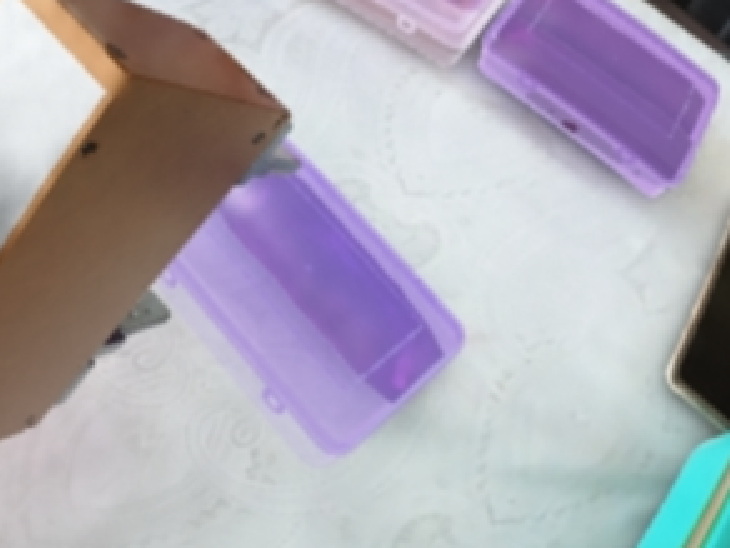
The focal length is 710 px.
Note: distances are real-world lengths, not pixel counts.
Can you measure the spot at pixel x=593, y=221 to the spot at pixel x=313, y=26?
21.8 cm
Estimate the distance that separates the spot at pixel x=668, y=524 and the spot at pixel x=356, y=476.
17.5 cm
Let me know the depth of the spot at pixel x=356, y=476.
35.8 cm
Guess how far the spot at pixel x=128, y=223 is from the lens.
17.5 cm
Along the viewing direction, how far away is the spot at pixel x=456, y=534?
35.6 cm
